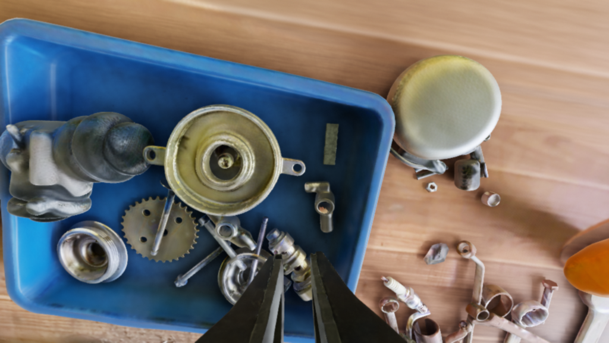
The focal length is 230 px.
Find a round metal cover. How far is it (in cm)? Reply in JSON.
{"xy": [438, 127], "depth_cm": 14.6}
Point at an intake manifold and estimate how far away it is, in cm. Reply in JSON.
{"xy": [44, 183], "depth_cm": 12.9}
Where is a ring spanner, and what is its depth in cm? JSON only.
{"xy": [486, 295], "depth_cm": 20.8}
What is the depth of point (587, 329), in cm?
22.2
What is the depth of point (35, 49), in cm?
14.1
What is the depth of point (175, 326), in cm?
16.8
